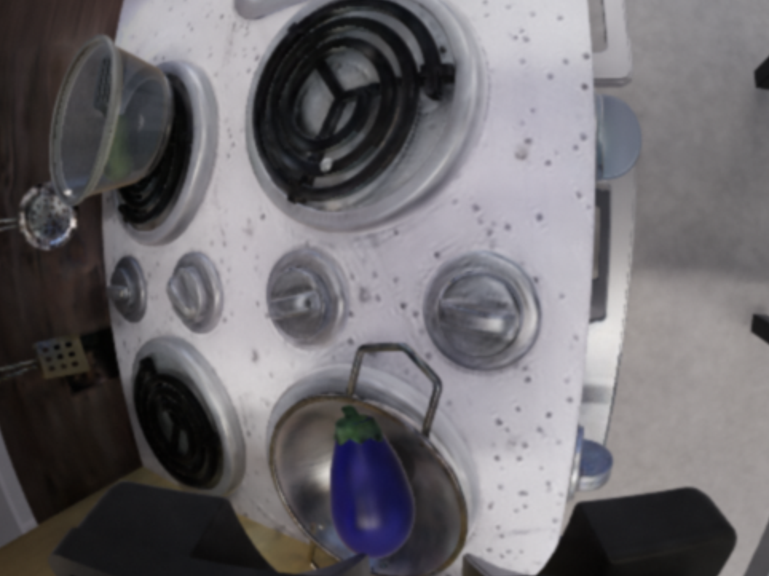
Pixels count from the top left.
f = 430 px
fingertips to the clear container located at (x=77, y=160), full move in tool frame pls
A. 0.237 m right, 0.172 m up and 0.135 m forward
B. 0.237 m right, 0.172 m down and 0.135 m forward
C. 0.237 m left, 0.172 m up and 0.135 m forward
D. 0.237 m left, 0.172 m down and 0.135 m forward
C.
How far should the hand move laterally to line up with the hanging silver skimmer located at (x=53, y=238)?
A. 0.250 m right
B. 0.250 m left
B.
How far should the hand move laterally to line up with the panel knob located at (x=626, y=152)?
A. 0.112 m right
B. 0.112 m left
A.
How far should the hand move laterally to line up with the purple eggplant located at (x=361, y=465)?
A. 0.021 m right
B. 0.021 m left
B.
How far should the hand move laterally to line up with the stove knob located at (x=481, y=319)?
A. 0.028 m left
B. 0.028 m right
B.
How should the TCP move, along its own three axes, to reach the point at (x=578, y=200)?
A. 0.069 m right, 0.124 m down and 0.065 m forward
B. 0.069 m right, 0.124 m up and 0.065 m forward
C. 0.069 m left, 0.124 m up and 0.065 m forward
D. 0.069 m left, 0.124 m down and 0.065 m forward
B.
